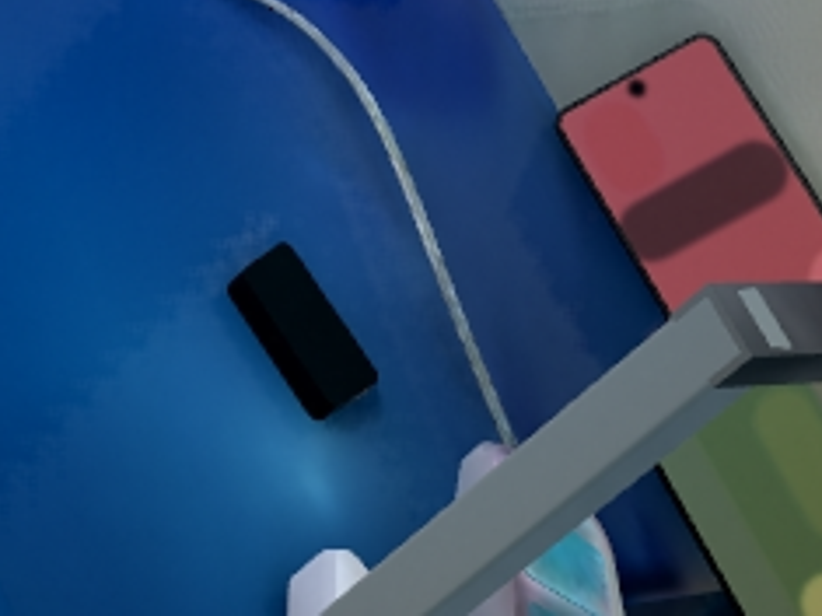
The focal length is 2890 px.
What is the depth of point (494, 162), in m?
1.14
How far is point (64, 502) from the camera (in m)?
0.87
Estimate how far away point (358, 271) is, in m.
1.04
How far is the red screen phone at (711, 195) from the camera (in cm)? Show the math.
Actual size: about 7.5 cm
Edges: (623, 248), (788, 150)
Size in the image = sqrt((788 - 623)^2 + (248 - 150)^2) = 192 px
Distance = focal length * actual size / size in the image = 2890 * 7.5 / 192 = 112.9 cm
